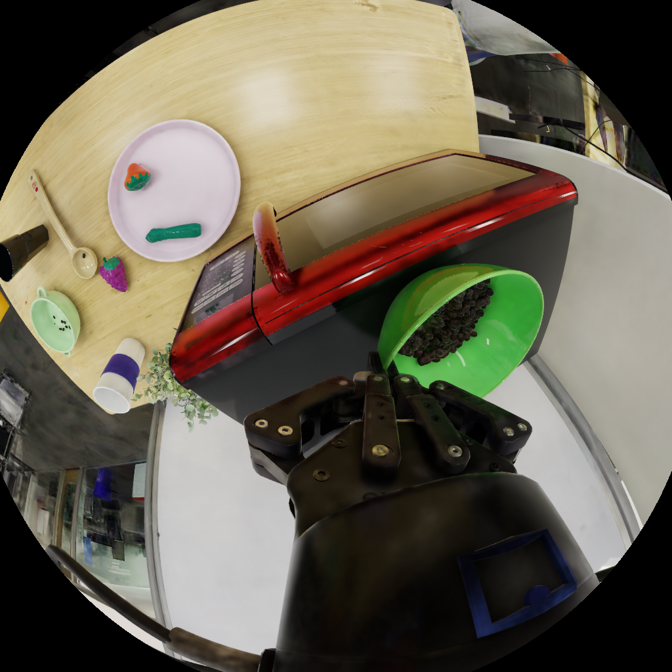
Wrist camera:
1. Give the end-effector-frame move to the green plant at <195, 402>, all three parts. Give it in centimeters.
26.0 cm to the left, 14.0 cm down and 12.7 cm forward
